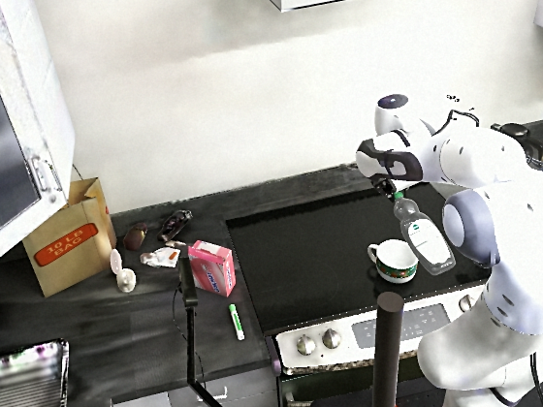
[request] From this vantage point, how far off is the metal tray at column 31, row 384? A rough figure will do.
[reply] roughly 1.5m
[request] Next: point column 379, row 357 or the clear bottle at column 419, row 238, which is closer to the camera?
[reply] point column 379, row 357
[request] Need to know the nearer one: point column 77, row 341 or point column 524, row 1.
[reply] point column 77, row 341
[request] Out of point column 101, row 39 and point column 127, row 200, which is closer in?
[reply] point column 101, row 39
